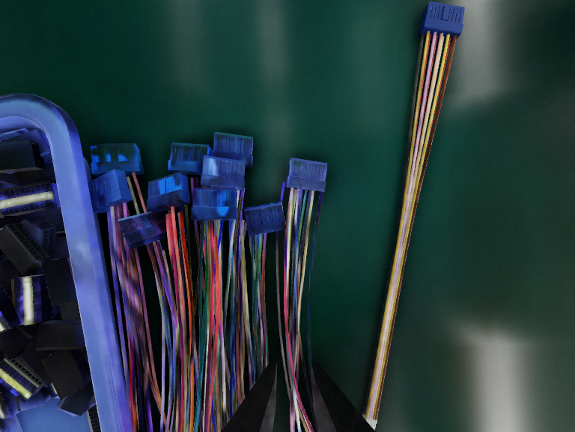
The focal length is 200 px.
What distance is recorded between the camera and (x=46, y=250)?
0.315 feet

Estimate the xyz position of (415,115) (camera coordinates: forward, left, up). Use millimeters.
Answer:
(112, -73, 57)

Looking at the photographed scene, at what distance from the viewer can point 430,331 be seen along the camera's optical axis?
114 mm

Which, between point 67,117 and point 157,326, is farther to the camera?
point 157,326

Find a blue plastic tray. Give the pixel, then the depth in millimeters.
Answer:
(111,379), 89 millimeters

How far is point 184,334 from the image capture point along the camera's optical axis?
101 millimetres

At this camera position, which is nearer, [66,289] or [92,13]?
[66,289]

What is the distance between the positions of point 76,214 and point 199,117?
0.08m

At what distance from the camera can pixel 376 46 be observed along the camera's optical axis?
11.7cm

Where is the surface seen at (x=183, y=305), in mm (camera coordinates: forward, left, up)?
(100, 53, -46)

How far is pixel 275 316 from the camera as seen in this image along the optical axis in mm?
115

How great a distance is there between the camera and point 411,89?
0.12 m

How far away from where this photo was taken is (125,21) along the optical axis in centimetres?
11.9

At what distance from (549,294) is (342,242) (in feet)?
0.40

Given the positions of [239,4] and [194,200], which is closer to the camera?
[194,200]

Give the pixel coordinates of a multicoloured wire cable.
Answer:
(451, 19)

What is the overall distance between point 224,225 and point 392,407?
0.469 feet

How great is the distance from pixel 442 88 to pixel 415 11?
51 mm

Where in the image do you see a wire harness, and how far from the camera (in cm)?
(102, 192), 10.1 cm

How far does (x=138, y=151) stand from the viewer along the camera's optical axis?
0.11 meters
